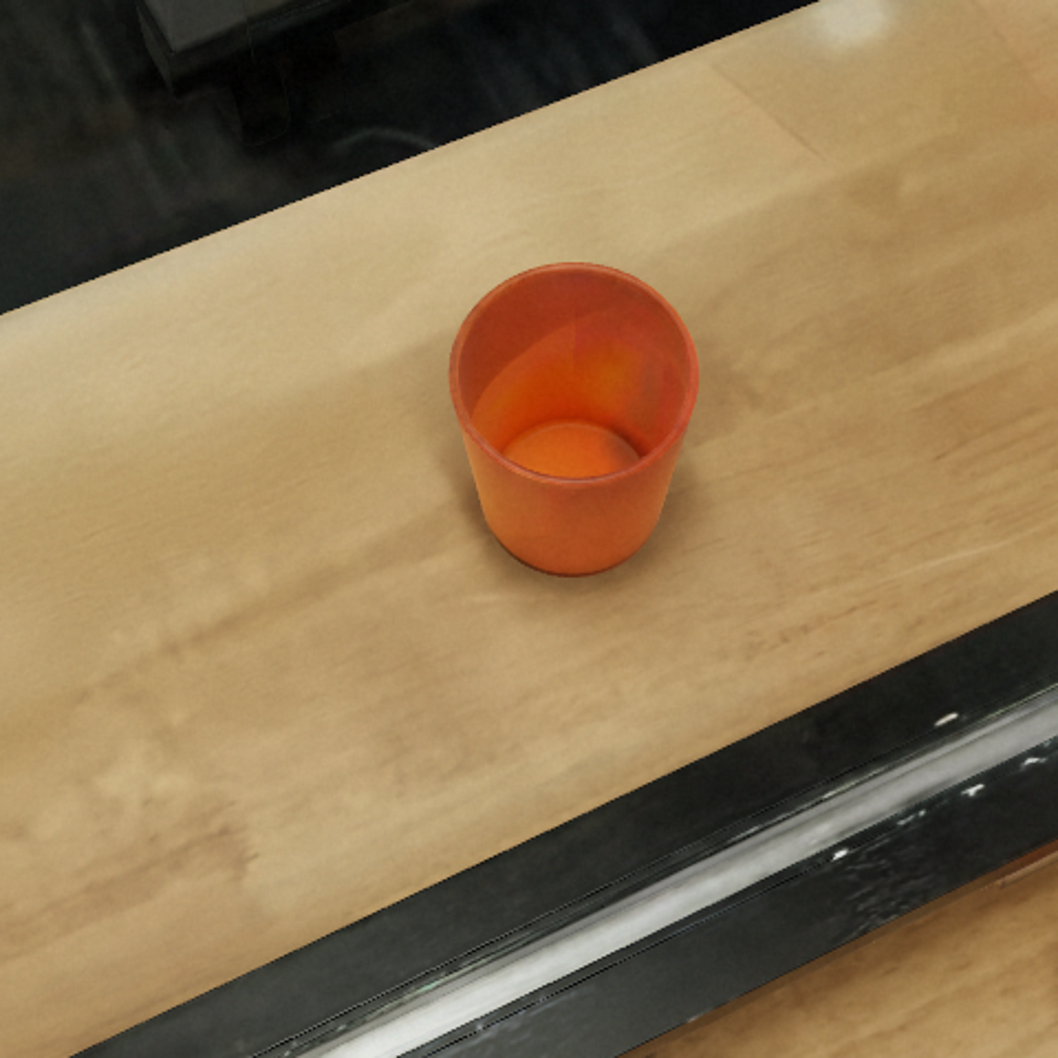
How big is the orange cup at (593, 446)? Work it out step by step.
True size ~ 10.0 cm
Opposite edges: (542, 264), (626, 559)
Size in the image = sqrt((626 - 542)**2 + (559 - 264)**2) = 307 px
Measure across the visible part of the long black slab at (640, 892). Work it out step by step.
True size ~ 7.0 cm
Opposite edges: (599, 805), (704, 1026)
Size in the image = sqrt((704 - 599)**2 + (1026 - 805)**2) = 245 px
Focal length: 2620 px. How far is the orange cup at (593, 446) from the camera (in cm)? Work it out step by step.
Depth = focal length * true size / size in the image = 2620 * 10.0 / 307 = 85.3 cm
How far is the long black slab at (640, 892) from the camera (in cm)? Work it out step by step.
Depth = focal length * true size / size in the image = 2620 * 7.0 / 245 = 74.9 cm
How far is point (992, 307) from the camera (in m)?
0.895
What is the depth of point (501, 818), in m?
0.813
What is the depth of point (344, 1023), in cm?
72.4
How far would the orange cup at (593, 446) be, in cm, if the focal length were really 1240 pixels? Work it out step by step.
Depth = focal length * true size / size in the image = 1240 * 10.0 / 307 = 40.4 cm
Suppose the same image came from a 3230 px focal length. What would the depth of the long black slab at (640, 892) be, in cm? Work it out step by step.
Depth = focal length * true size / size in the image = 3230 * 7.0 / 245 = 92.3 cm
